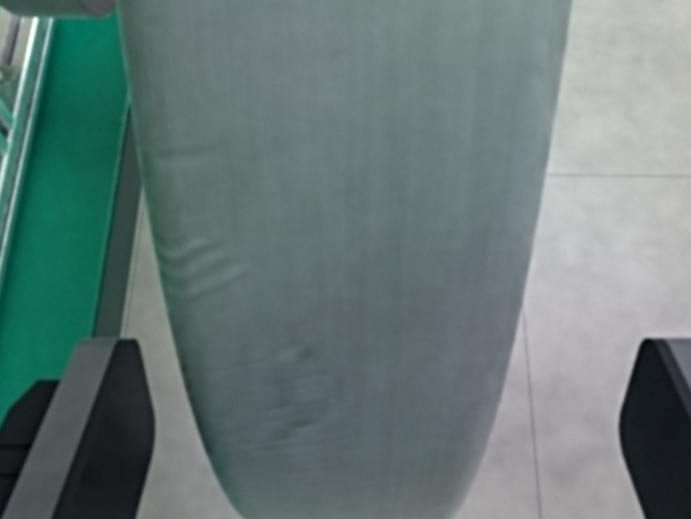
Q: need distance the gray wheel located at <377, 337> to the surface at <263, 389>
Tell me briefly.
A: Roughly 0.014 m.
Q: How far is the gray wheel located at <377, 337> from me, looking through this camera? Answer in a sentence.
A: I'd estimate 0.074 m.
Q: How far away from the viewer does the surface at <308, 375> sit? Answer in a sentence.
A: It's 0.078 m away.
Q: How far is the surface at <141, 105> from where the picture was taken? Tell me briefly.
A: Roughly 0.062 m from the viewpoint.
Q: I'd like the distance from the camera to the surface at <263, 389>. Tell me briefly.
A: 0.080 m, roughly.
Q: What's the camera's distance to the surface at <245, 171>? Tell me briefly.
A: Estimated at 0.063 m.
